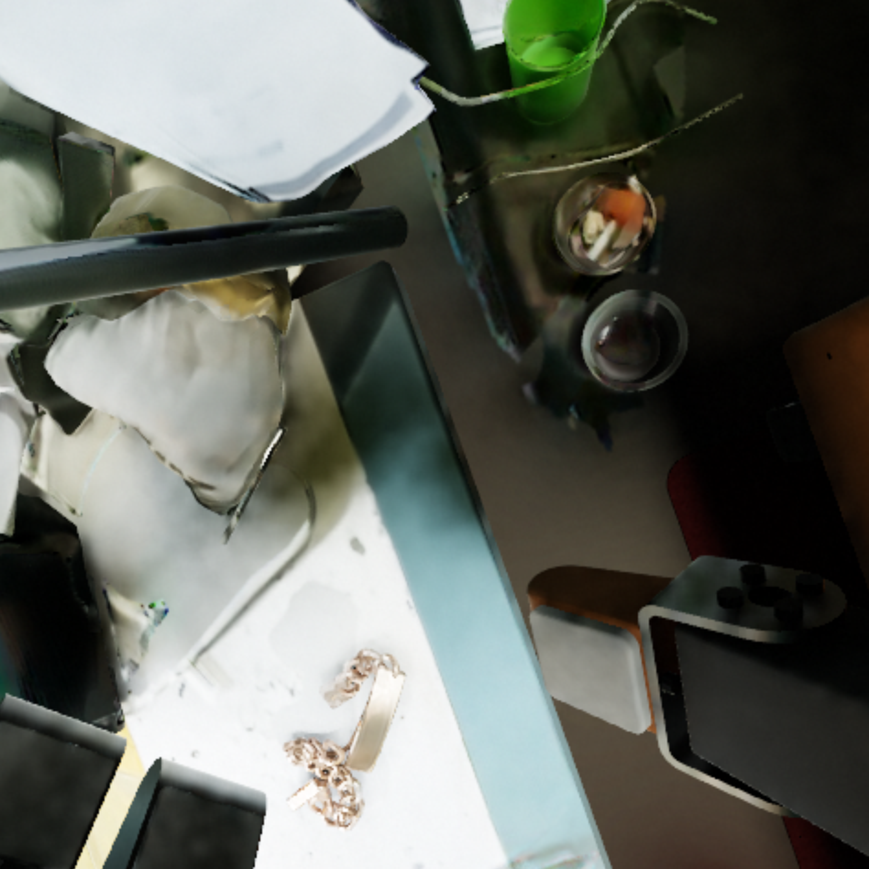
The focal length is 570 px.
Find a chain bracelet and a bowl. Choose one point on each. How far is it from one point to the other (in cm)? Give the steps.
Chain bracelet: pixel (371, 726), depth ≈ 21.6 cm
Bowl: pixel (616, 352), depth ≈ 57.2 cm
Offset across the image ≈ 31.9 cm
Depth offset = 57.2 − 21.6 = 35.6 cm
Distance = √(offset across the image² + depth offset²) = √(31.9² + 35.6²) = 47.8 cm
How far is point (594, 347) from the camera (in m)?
0.58
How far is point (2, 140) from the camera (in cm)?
19.4
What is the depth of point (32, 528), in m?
0.23
